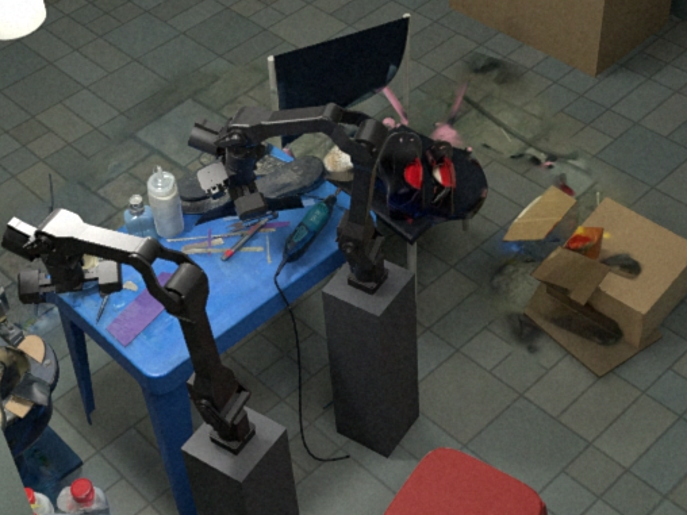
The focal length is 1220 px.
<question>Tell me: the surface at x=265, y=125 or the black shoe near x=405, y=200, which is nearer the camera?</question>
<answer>surface at x=265, y=125</answer>
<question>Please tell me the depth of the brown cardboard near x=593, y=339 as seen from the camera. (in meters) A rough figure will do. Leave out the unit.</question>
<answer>3.0</answer>
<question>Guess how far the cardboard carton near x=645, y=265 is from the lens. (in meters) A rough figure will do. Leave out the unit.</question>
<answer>3.0</answer>
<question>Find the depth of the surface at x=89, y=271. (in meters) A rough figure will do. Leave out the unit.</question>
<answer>2.2</answer>
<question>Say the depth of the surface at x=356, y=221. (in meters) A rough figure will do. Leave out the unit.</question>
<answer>2.4</answer>
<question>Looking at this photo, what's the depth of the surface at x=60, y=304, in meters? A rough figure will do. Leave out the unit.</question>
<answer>2.6</answer>
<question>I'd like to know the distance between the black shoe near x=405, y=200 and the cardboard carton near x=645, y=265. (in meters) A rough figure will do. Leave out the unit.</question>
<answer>0.6</answer>
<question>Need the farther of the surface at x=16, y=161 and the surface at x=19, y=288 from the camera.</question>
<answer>surface at x=16, y=161</answer>
